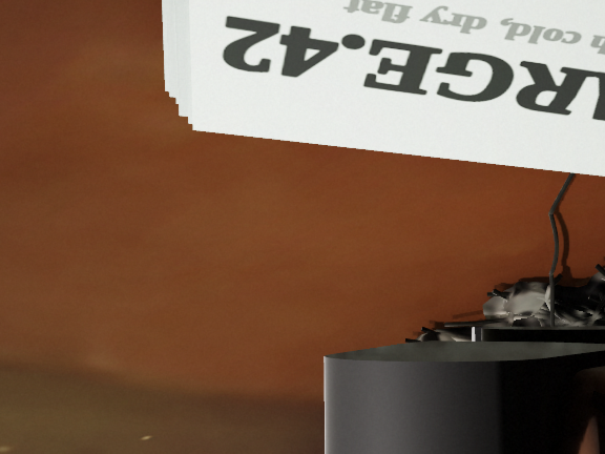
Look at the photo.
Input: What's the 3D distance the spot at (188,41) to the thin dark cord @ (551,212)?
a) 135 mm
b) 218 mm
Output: a
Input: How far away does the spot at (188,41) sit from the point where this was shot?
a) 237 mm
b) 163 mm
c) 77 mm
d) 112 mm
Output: d
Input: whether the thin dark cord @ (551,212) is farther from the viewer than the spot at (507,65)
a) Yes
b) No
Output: a
